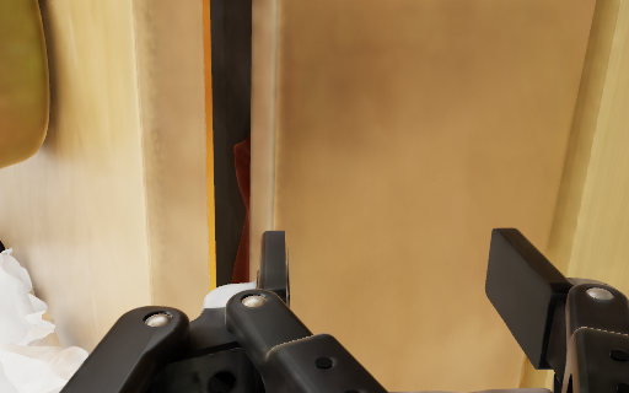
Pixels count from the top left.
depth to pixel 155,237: 184 mm
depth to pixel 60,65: 224 mm
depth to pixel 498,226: 314 mm
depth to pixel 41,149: 274 mm
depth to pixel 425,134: 254 mm
